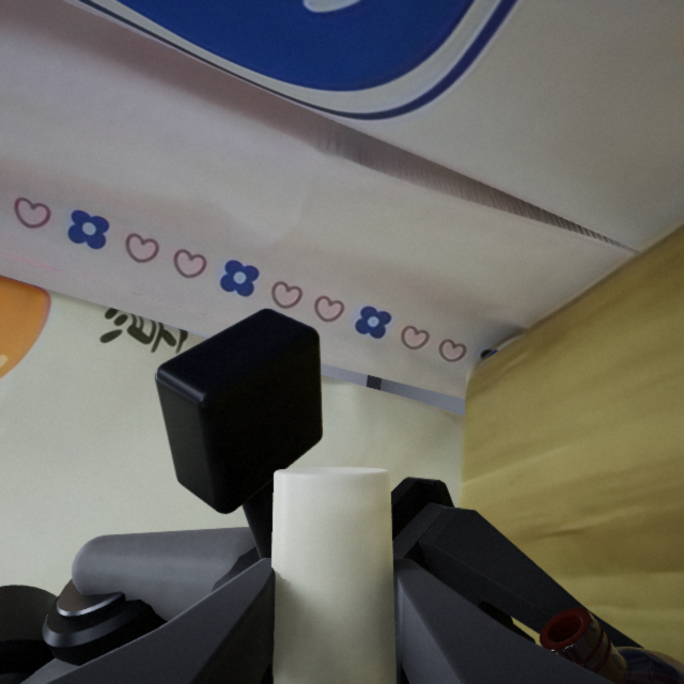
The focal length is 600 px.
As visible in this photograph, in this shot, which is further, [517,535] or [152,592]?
[517,535]

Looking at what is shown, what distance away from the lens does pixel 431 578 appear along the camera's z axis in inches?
2.84

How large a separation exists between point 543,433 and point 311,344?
36.0 centimetres

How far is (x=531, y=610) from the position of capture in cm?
15.1

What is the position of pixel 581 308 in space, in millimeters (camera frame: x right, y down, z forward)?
(187, -26, 468)

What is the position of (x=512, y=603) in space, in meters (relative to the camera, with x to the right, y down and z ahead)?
(0.044, 0.067, 0.155)

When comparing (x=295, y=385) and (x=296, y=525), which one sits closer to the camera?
(x=296, y=525)

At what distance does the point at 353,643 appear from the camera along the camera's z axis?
0.071 meters

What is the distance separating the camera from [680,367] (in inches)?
14.15

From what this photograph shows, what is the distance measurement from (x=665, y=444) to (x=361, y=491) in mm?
340

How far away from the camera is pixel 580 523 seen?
1.331 ft

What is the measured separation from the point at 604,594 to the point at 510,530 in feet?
0.379

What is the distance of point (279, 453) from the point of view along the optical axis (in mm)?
168

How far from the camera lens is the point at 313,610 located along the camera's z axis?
0.236 ft

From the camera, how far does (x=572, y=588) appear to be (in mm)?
397

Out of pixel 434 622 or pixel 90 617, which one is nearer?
pixel 434 622
